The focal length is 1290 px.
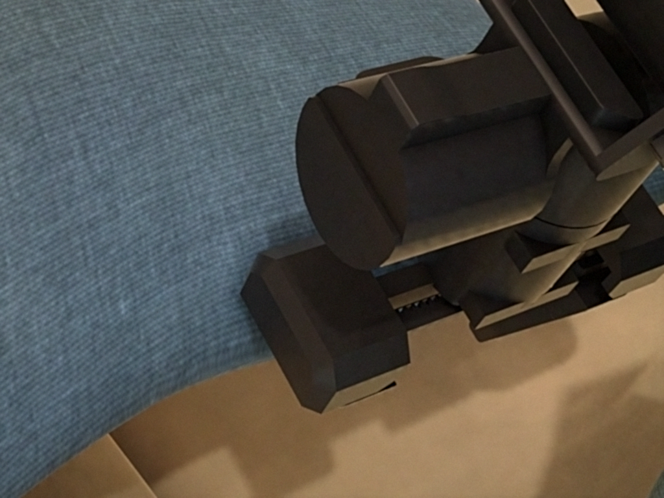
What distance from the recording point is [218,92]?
513 mm

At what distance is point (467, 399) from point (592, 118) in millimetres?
350

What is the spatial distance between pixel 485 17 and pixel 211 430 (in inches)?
10.53

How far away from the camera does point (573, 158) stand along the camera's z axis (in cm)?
41.8

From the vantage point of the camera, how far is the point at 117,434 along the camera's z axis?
0.715 m

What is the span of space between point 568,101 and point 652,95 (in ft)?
0.134

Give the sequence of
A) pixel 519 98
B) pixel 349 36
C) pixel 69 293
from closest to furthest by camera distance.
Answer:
pixel 519 98 → pixel 69 293 → pixel 349 36

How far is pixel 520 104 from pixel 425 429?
353mm

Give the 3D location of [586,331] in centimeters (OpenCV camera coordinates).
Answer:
(14.2, 4.6, 71.5)

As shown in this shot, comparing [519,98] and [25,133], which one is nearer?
[519,98]

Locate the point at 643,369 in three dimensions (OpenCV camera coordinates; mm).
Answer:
(171, 66, 706)

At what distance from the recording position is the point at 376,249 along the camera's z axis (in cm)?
38.3

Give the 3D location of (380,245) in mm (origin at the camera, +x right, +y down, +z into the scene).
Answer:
(14, -1, 381)

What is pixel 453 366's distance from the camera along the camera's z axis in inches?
28.07

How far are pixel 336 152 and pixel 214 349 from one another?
134 millimetres

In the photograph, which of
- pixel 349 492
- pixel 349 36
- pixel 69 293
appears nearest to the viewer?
pixel 69 293

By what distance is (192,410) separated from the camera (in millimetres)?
716

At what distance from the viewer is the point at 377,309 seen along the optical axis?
1.545 ft

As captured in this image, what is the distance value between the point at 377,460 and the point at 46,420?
0.940 feet

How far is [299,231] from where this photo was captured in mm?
512

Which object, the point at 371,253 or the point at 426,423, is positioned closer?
the point at 371,253

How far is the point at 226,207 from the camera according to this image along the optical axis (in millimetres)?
497

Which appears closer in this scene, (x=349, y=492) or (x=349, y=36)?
(x=349, y=36)
